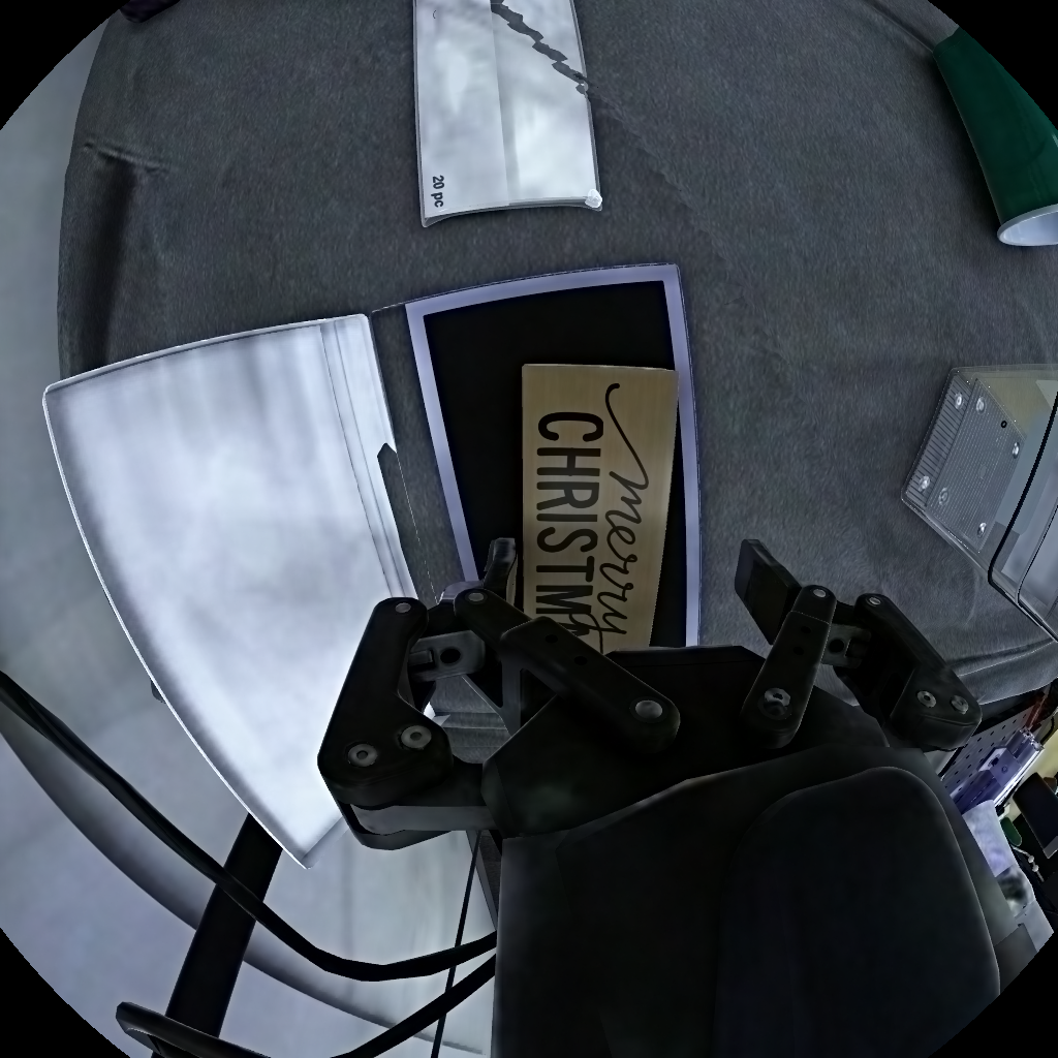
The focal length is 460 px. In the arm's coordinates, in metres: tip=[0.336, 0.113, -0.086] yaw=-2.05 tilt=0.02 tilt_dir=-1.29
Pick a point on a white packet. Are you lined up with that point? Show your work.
White packet: pixel (524, 54)
Spot straight below the gripper: (624, 539)
Offset right in the image ≈ -0.041 m
Offset up in the image ≈ 0.200 m
Image right, in the arm's axes = (cos(yaw), sin(yaw)) = (cos(-2.05), sin(-2.05)) = (-0.461, -0.887)
Image up, in the arm's axes = (-sin(yaw), cos(yaw)) = (0.887, -0.461)
Move = offset right × image right + offset up × image up = -0.041 × (-0.461, -0.887) + 0.200 × (0.887, -0.461) = (0.196, -0.056) m
Target = tip + move = (0.336, 0.113) + (0.196, -0.056) = (0.532, 0.057) m
Distance to move = √(0.196² + (-0.056)²) = 0.204 m
Lined up (within 0.02 m)? 0.204 ≥ 0.02, so no
